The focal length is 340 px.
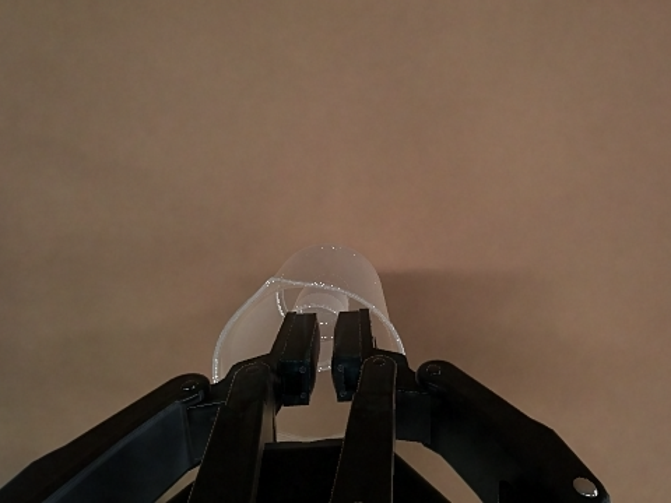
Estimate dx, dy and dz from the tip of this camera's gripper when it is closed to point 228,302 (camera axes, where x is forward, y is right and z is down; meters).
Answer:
(0.062, -0.067, -0.006)

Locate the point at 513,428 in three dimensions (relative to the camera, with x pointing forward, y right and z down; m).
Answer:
(0.081, 0.046, 0.045)

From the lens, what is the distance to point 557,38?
186mm

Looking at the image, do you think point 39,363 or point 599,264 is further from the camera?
point 39,363

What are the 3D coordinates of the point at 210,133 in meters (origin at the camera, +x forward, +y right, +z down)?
(0.213, -0.072, -0.071)

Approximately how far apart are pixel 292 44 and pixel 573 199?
20.0cm

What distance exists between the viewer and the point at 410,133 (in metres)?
0.204

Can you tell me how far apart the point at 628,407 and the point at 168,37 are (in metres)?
0.402

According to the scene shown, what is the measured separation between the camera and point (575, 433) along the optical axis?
244 millimetres

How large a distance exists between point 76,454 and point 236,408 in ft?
0.118

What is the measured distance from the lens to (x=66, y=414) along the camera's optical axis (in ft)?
0.861

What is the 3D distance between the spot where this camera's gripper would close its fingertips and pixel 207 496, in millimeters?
107

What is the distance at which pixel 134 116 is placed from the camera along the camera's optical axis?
8.41 inches

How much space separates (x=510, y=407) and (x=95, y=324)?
258mm

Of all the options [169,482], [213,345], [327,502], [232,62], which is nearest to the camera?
[327,502]

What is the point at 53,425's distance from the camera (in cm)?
26.5

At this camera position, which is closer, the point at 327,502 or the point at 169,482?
the point at 327,502

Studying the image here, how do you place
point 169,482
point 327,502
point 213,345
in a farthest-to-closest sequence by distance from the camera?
point 213,345
point 169,482
point 327,502

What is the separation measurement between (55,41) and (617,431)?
1.501 ft

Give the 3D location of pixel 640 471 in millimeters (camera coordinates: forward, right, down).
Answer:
(249, 252, 181)

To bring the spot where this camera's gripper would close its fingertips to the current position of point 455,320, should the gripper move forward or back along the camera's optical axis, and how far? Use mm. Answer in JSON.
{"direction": "forward", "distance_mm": 55}

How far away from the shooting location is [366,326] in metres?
0.153

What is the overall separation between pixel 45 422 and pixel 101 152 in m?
0.195

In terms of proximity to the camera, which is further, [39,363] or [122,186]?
[39,363]

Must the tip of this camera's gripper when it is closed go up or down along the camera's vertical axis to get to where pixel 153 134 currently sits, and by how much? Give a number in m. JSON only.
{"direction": "up", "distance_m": 0.109}

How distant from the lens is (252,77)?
0.204 metres

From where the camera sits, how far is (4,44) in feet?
0.688
